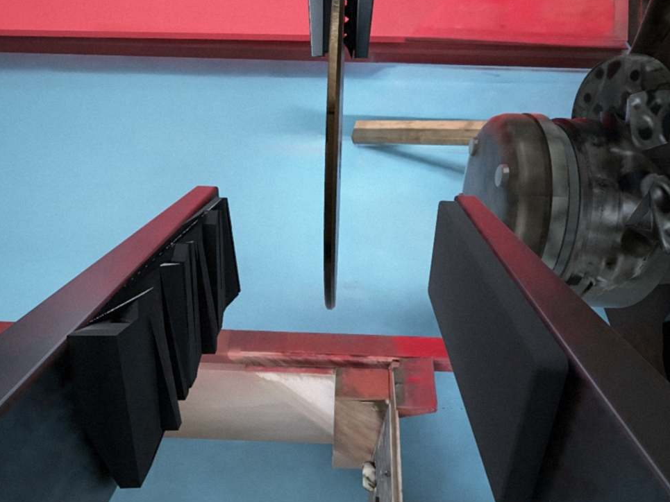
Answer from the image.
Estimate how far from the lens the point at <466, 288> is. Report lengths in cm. 6.2 cm.
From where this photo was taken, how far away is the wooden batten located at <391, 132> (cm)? 109.3 cm.
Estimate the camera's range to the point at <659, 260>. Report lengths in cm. 25.5 cm.
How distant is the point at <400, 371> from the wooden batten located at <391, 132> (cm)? 74.4 cm.
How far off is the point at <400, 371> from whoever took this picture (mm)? 473 mm.
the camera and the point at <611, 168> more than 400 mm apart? Nope.
